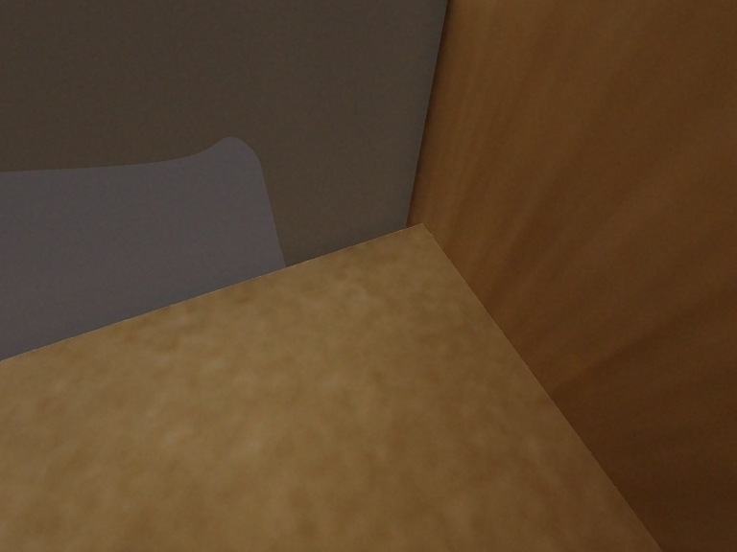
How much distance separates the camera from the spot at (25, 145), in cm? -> Depth: 9.5cm.
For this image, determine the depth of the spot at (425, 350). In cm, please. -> The depth is 13.9cm.
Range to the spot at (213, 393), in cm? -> It's 12.6cm away.
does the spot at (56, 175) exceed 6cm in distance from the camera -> Yes.
